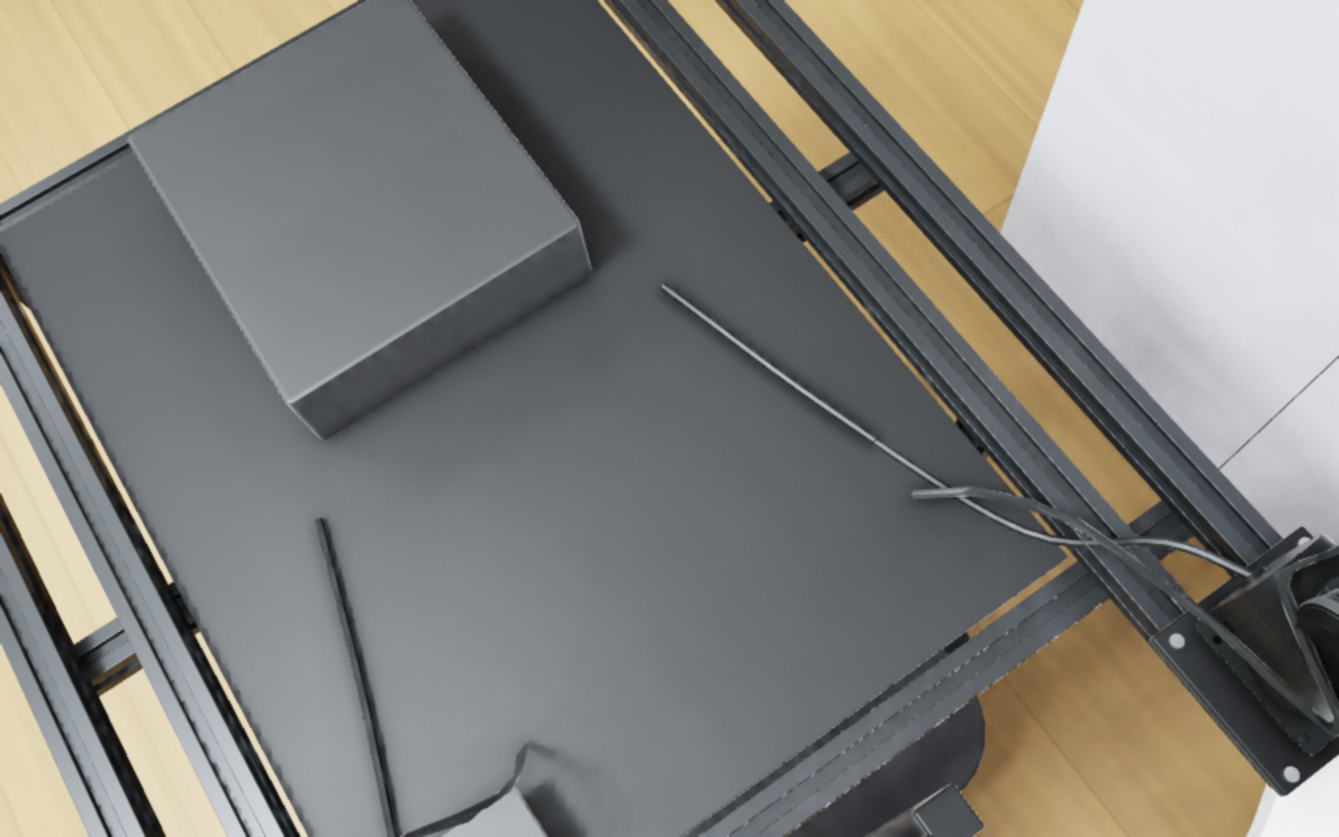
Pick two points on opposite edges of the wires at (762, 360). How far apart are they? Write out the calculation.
Actual size ≈ 19.0 cm
Edge pixels: (661, 287), (874, 441)
Size in the image = sqrt((874 - 661)^2 + (441 - 287)^2) = 263 px
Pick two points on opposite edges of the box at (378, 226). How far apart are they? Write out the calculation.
Actual size ≈ 26.9 cm
Edge pixels: (271, 55), (459, 355)
Size in the image = sqrt((459 - 271)^2 + (355 - 55)^2) = 354 px
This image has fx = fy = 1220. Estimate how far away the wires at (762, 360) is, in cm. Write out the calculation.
Depth = focal length * actual size / size in the image = 1220 * 19.0 / 263 = 88.1 cm
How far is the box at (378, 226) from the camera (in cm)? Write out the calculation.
Depth = focal length * actual size / size in the image = 1220 * 26.9 / 354 = 92.7 cm
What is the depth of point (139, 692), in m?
1.588
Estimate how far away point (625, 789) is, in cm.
76.1
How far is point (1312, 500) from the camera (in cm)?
132.8
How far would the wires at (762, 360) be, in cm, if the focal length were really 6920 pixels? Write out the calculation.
Depth = focal length * actual size / size in the image = 6920 * 19.0 / 263 = 499.9 cm
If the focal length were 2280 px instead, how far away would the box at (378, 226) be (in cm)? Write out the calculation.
Depth = focal length * actual size / size in the image = 2280 * 26.9 / 354 = 173.3 cm
